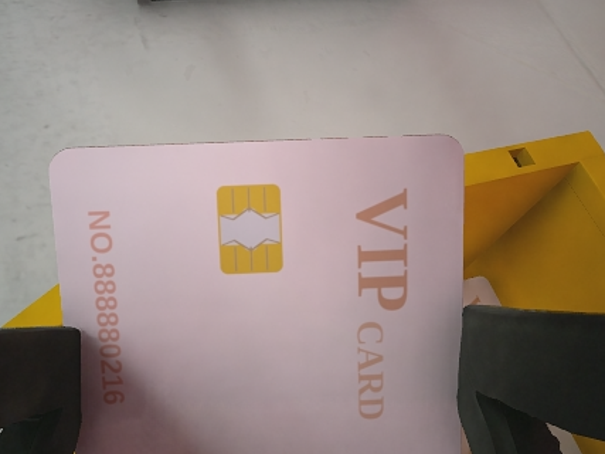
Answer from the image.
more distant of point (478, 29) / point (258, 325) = point (478, 29)
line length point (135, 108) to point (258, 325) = 19.0 cm
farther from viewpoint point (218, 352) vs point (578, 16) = point (578, 16)
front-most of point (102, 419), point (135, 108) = point (102, 419)
